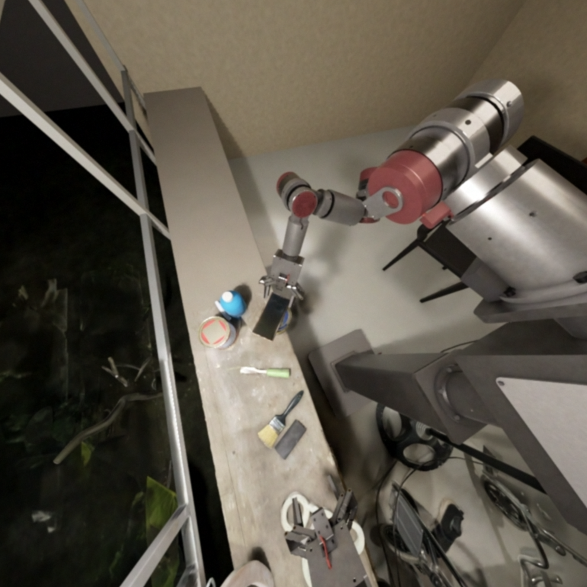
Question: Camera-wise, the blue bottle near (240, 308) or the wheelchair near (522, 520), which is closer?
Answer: The blue bottle

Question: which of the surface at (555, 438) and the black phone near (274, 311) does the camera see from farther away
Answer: The black phone near (274, 311)

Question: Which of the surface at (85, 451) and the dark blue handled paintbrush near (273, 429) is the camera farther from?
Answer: The surface at (85, 451)

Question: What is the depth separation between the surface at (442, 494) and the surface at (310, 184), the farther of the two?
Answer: 67.1 cm

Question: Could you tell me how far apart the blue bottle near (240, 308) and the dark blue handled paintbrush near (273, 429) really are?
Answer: 44.7 cm

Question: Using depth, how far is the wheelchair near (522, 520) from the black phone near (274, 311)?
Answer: 163.0 cm

